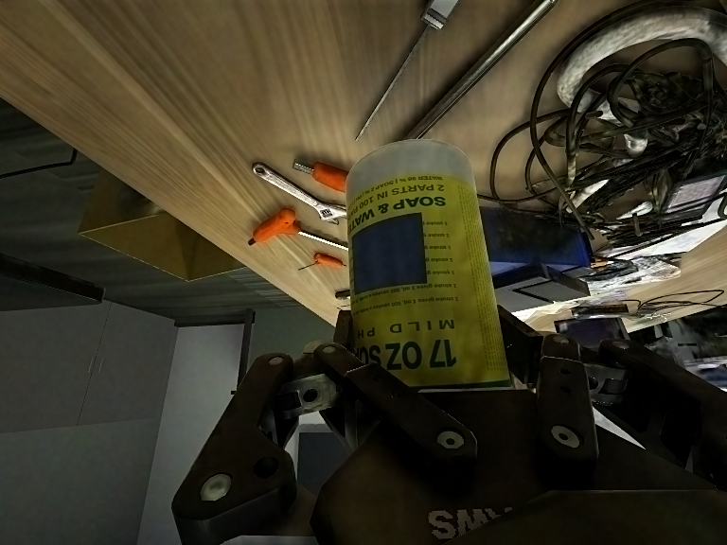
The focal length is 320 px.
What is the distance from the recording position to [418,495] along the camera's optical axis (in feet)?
0.207

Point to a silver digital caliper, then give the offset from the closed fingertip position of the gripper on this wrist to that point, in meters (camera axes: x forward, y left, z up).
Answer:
[438,15], offset (0.031, -0.019, 0.189)

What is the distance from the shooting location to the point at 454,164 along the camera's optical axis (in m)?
0.145

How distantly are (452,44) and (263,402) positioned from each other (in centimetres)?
25.9

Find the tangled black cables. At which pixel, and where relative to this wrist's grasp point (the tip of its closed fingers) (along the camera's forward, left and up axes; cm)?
(597,197), offset (21.1, -25.5, 11.6)

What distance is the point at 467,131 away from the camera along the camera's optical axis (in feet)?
0.986

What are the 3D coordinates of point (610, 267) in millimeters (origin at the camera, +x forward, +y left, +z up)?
(616, -481, 10)

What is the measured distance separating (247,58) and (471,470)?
28.1 cm

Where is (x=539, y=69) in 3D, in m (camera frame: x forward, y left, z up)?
(0.244, -0.136, 0.157)

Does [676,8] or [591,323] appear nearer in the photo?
[676,8]

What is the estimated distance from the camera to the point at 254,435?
77 millimetres

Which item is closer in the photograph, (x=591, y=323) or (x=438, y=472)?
(x=438, y=472)

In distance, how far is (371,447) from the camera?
7.6 centimetres

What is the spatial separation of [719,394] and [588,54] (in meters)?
0.234

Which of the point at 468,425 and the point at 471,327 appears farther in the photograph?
the point at 471,327

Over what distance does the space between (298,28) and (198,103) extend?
0.113 meters

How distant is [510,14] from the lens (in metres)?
0.208

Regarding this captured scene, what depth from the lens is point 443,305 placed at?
4.78 inches

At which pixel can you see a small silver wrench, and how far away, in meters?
[271, 176], 0.351 meters

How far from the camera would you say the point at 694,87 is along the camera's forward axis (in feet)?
0.815
